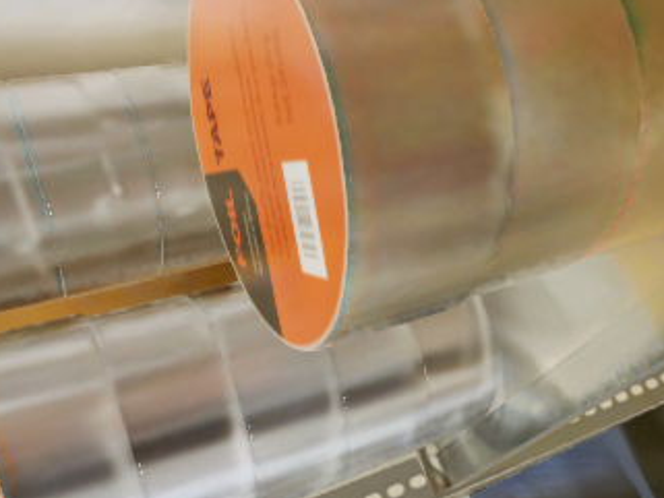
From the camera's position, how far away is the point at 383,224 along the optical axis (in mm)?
171

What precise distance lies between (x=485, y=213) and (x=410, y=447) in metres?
0.233

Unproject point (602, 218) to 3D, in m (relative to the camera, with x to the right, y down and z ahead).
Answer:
(0.088, -0.010, 0.217)

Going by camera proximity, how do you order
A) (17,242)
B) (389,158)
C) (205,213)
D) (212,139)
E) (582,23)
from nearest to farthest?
(389,158) < (582,23) < (212,139) < (17,242) < (205,213)

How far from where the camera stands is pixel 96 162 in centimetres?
35.4

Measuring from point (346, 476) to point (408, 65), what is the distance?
0.869ft

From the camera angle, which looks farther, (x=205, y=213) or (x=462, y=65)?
(x=205, y=213)

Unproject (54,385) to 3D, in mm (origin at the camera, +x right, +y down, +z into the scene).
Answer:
(-119, 59, 300)

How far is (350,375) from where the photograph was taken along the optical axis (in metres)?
0.346

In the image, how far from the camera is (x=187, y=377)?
319 millimetres

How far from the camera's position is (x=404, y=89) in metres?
0.168

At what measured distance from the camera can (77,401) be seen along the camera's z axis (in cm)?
29.8

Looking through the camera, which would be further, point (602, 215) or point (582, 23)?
point (602, 215)

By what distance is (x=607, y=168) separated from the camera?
0.204m

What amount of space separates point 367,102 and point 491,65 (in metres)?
0.039

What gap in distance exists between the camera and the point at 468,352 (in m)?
0.378

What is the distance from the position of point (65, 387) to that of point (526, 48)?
0.233 metres

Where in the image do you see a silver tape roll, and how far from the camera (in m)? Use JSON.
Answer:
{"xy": [352, 236], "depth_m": 0.169}
